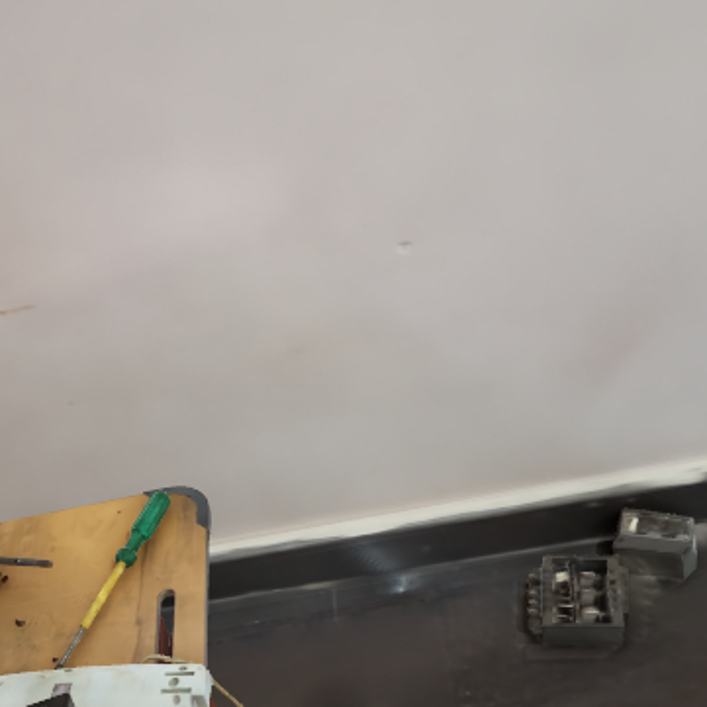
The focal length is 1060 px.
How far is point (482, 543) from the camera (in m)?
1.708
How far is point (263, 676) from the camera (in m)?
1.633
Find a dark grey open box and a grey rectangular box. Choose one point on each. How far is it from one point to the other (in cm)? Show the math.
Dark grey open box: pixel (598, 590), depth ≈ 160.6 cm
Grey rectangular box: pixel (672, 543), depth ≈ 161.0 cm
Offset in the image plane ≈ 13.4 cm
Depth offset = 161.0 - 160.6 = 0.4 cm
Distance = √(offset in the image plane² + depth offset²) = √(13.4² + 0.4²) = 13.4 cm
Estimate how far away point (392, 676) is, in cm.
159.3
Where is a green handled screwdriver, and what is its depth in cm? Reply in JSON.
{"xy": [143, 535], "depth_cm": 114.1}
